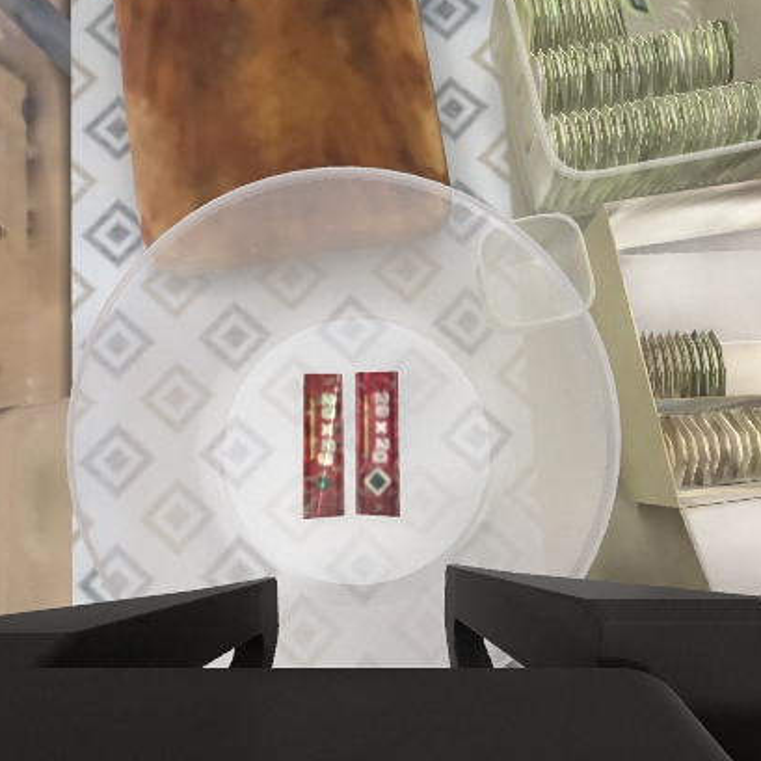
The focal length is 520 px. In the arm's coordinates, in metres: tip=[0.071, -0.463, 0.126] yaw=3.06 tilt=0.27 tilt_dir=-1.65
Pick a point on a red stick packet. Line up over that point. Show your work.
Red stick packet: at (373, 443)
Going straight down, the gripper lands at: (374, 531)
Offset right in the image ≈ -0.001 m
Offset up in the image ≈ 0.052 m
Image right, in the arm's axes = (cos(yaw), sin(yaw)) = (cos(3.06), sin(3.06)) = (-0.997, 0.082)
Image up, in the arm's axes = (-sin(yaw), cos(yaw)) = (-0.082, -0.997)
Move = offset right × image right + offset up × image up = -0.001 × (-0.997, 0.082) + 0.052 × (-0.082, -0.997) = (-0.003, -0.052) m
Target = tip + move = (0.071, -0.463) + (-0.003, -0.052) = (0.068, -0.515) m
Distance to move = √((-0.003)² + (-0.052)²) = 0.052 m
Lined up before moving (within 0.02 m)? 0.052 ≥ 0.02, so no
